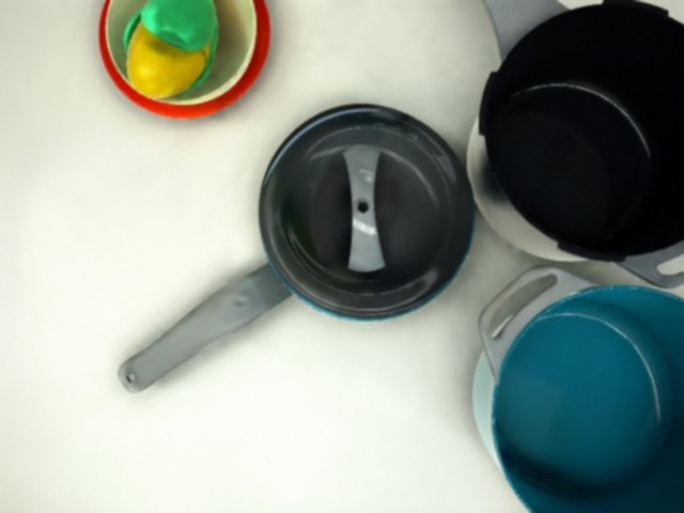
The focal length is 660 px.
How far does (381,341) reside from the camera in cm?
36.6

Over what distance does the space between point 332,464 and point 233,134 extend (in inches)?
7.64

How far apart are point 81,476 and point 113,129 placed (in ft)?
0.645

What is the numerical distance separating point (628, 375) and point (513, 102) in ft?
0.535

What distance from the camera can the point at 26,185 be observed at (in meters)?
0.380

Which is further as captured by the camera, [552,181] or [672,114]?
[552,181]

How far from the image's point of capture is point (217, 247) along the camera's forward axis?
0.373 meters

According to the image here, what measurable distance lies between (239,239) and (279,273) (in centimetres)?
4.5

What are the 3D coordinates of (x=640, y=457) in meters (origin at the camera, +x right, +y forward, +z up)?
(0.159, 0.351, -0.107)

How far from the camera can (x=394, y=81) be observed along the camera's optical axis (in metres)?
0.376

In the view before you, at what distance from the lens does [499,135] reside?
1.211 ft

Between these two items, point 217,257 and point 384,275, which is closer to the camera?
point 384,275

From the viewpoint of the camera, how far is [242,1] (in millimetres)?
353

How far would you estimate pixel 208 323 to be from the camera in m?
0.344

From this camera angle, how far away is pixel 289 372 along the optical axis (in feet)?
1.202

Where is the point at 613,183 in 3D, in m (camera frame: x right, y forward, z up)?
(0.151, 0.365, 0.041)

